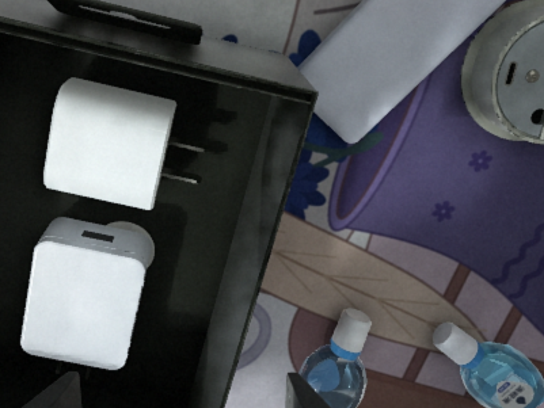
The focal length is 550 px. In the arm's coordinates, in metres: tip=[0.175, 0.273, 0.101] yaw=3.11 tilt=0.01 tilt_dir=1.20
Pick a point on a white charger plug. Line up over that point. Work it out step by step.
White charger plug: at (91, 269)
Spot straight below the gripper: (196, 229)
Offset right in the image ≈ -0.041 m
Offset up in the image ≈ -0.005 m
Image right, in the arm's axes = (cos(yaw), sin(yaw)) = (cos(3.11), sin(3.11)) = (-1.000, 0.032)
Image up, in the arm's axes = (-sin(yaw), cos(yaw)) = (-0.032, -1.000)
Move = offset right × image right + offset up × image up = -0.041 × (-1.000, 0.032) + (-0.005) × (-0.032, -1.000) = (0.041, 0.004) m
Goal = tip + move = (0.175, 0.273) + (0.041, 0.004) = (0.216, 0.277) m
Distance to move = √(0.041² + 0.004²) = 0.041 m
Lined up before the move (within 0.02 m)? 0.041 ≥ 0.02, so no
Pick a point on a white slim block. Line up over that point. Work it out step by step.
White slim block: at (399, 41)
Spot straight below the gripper: (196, 229)
Offset right in the image ≈ 0.078 m
Offset up in the image ≈ 0.082 m
Image right, in the arm's axes = (cos(yaw), sin(yaw)) = (cos(3.11), sin(3.11)) = (-1.000, 0.032)
Image up, in the arm's axes = (-sin(yaw), cos(yaw)) = (-0.032, -1.000)
Move = offset right × image right + offset up × image up = 0.078 × (-1.000, 0.032) + 0.082 × (-0.032, -1.000) = (-0.081, -0.080) m
Goal = tip + move = (0.175, 0.273) + (-0.081, -0.080) = (0.094, 0.193) m
Distance to move = √((-0.081)² + (-0.080)²) = 0.114 m
Lined up before the move (within 0.02 m)? 0.114 ≥ 0.02, so no
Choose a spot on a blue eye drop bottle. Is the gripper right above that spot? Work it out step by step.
Blue eye drop bottle: at (520, 382)
Spot straight below the gripper: (196, 229)
Offset right in the image ≈ 0.142 m
Offset up in the image ≈ -0.066 m
Image right, in the arm's axes = (cos(yaw), sin(yaw)) = (cos(3.11), sin(3.11)) = (-1.000, 0.032)
Image up, in the arm's axes = (-sin(yaw), cos(yaw)) = (-0.032, -1.000)
Move = offset right × image right + offset up × image up = 0.142 × (-1.000, 0.032) + (-0.066) × (-0.032, -1.000) = (-0.140, 0.071) m
Goal = tip + move = (0.175, 0.273) + (-0.140, 0.071) = (0.035, 0.344) m
Distance to move = √((-0.140)² + 0.071²) = 0.157 m
Lined up (within 0.02 m)? 0.157 ≥ 0.02, so no
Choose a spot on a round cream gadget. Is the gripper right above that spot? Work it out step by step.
Round cream gadget: at (502, 58)
Spot straight below the gripper: (196, 229)
Offset right in the image ≈ 0.112 m
Offset up in the image ≈ 0.077 m
Image right, in the arm's axes = (cos(yaw), sin(yaw)) = (cos(3.11), sin(3.11)) = (-1.000, 0.032)
Image up, in the arm's axes = (-sin(yaw), cos(yaw)) = (-0.032, -1.000)
Move = offset right × image right + offset up × image up = 0.112 × (-1.000, 0.032) + 0.077 × (-0.032, -1.000) = (-0.114, -0.073) m
Goal = tip + move = (0.175, 0.273) + (-0.114, -0.073) = (0.061, 0.200) m
Distance to move = √((-0.114)² + (-0.073)²) = 0.135 m
Lined up (within 0.02 m)? 0.135 ≥ 0.02, so no
